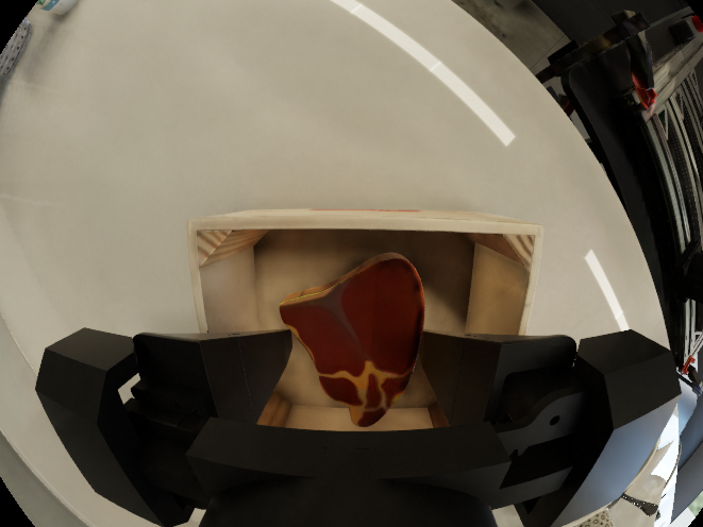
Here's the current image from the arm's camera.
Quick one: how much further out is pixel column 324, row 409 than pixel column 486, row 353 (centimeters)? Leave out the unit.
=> 10.4
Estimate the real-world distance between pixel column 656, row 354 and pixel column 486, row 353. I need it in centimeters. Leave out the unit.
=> 5.1
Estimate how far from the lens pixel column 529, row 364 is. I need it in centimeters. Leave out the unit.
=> 6.5
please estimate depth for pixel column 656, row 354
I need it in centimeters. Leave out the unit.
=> 4.2
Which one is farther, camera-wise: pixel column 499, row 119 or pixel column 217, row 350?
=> pixel column 499, row 119
